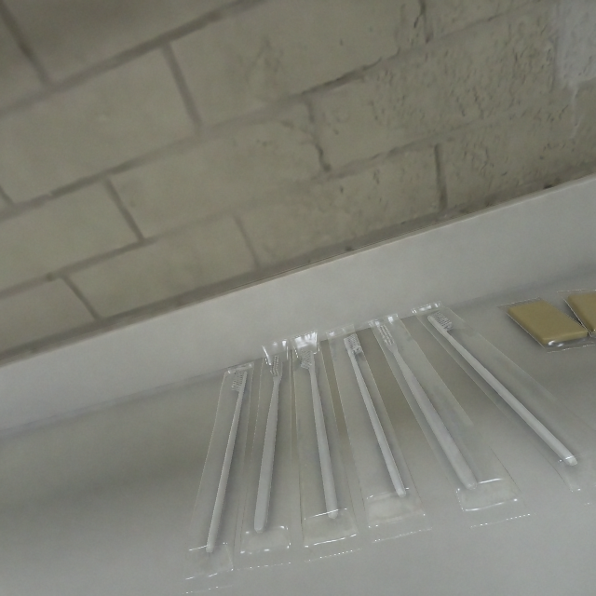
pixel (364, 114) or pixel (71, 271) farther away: pixel (71, 271)
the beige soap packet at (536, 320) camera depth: 25.5 cm
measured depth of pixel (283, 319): 33.3 cm
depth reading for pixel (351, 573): 15.6 cm
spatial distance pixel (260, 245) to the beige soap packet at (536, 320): 27.7 cm
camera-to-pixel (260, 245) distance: 30.9 cm
